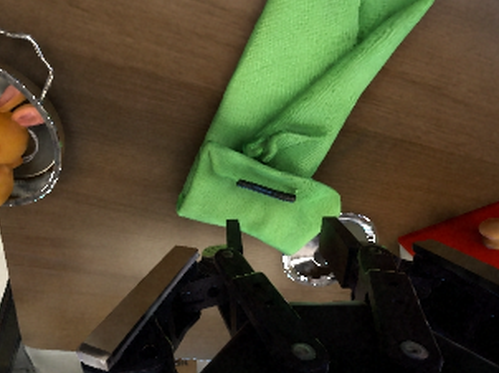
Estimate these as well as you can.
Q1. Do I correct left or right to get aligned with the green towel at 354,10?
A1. Right

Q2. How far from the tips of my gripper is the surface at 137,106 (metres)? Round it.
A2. Roughly 0.13m

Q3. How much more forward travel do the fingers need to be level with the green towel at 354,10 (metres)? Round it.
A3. Roughly 0.07m

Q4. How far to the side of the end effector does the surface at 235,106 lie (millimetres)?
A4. Left: 24mm

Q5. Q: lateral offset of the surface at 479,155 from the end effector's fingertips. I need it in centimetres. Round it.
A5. Right: 19cm

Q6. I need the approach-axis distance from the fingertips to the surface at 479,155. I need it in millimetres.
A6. Roughly 112mm

